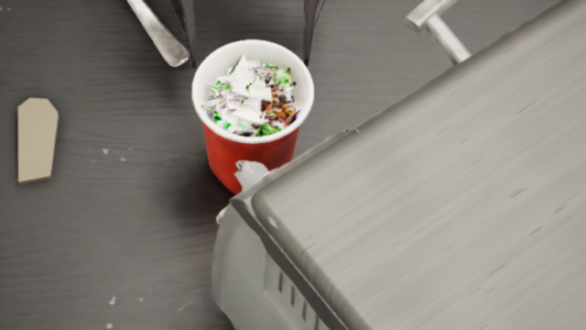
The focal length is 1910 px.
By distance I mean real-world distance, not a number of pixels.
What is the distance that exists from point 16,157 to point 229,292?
21.2cm

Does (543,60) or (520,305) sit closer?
(520,305)

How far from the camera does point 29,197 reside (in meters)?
1.304

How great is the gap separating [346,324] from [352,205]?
0.071 meters

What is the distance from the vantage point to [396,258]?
1.052 meters

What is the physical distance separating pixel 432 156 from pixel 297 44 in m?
0.310

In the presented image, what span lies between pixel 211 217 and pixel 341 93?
137 mm

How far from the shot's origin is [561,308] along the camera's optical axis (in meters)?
1.039

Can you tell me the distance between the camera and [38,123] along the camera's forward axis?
4.357 ft

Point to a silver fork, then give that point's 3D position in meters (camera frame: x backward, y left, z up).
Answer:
[141,10], at (-1.380, 0.110, 0.112)

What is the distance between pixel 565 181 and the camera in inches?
42.54

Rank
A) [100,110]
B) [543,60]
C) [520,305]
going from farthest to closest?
[100,110], [543,60], [520,305]

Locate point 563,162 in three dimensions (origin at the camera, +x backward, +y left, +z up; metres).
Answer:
(-1.087, -0.154, 0.001)

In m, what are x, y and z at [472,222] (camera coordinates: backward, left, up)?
(-1.065, -0.100, -0.032)

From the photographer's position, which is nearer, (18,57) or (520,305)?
(520,305)

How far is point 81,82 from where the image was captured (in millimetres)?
1354

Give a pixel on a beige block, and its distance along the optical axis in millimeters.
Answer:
[42,139], 1322 millimeters

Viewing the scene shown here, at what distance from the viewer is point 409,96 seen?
1.110 metres

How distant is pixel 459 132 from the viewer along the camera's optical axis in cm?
109.5
